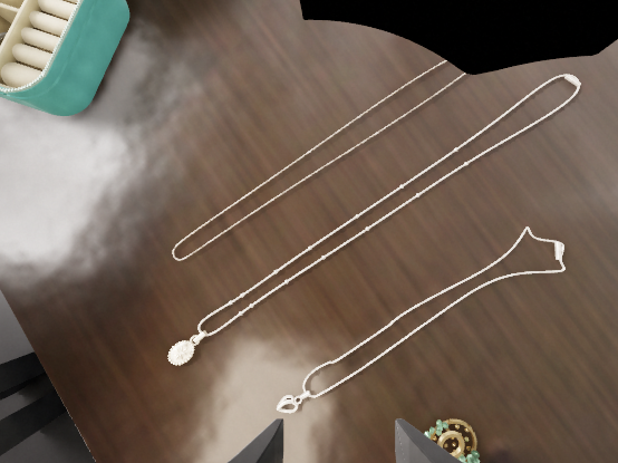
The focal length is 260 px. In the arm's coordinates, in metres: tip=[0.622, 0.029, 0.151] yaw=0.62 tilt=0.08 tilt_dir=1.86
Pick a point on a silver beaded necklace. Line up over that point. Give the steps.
Silver beaded necklace: pixel (176, 353)
Spot straight below the gripper: (332, 359)
Error right in the picture ≈ -0.091 m
Error up in the picture ≈ 0.006 m
Picture right, in the arm's axes = (cos(yaw), sin(yaw)) = (cos(0.62), sin(0.62)) = (0.814, 0.581)
Picture up, in the arm's axes = (-sin(yaw), cos(yaw)) = (-0.581, 0.814)
Move = error right × picture right + error up × picture up = -0.091 × (0.814, 0.581) + 0.006 × (-0.581, 0.814) = (-0.078, -0.048) m
New position = tip + move = (0.622, 0.029) + (-0.078, -0.048) = (0.544, -0.019) m
Length of the move = √((-0.078)² + (-0.048)²) = 0.092 m
Lined up already (within 0.02 m)? 0.092 ≥ 0.02, so no
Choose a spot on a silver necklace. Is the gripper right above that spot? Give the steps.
Silver necklace: pixel (303, 395)
Spot straight below the gripper: (332, 359)
Error right in the picture ≈ -0.016 m
Error up in the picture ≈ -0.018 m
Picture right, in the arm's axes = (cos(yaw), sin(yaw)) = (cos(0.62), sin(0.62)) = (0.814, 0.581)
Picture up, in the arm's axes = (-sin(yaw), cos(yaw)) = (-0.581, 0.814)
Move = error right × picture right + error up × picture up = -0.016 × (0.814, 0.581) + (-0.018) × (-0.581, 0.814) = (-0.003, -0.024) m
New position = tip + move = (0.622, 0.029) + (-0.003, -0.024) = (0.619, 0.005) m
Length of the move = √((-0.003)² + (-0.024)²) = 0.024 m
Lined up (within 0.02 m)? 0.024 ≥ 0.02, so no
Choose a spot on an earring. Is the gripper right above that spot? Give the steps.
Earring: pixel (469, 461)
Spot straight below the gripper: (332, 359)
Error right in the picture ≈ 0.074 m
Error up in the picture ≈ -0.051 m
Picture right, in the arm's axes = (cos(yaw), sin(yaw)) = (cos(0.62), sin(0.62)) = (0.814, 0.581)
Picture up, in the arm's axes = (-sin(yaw), cos(yaw)) = (-0.581, 0.814)
Move = error right × picture right + error up × picture up = 0.074 × (0.814, 0.581) + (-0.051) × (-0.581, 0.814) = (0.090, 0.001) m
New position = tip + move = (0.622, 0.029) + (0.090, 0.001) = (0.712, 0.030) m
Length of the move = √(0.090² + 0.001²) = 0.090 m
Lined up (within 0.02 m)? 0.090 ≥ 0.02, so no
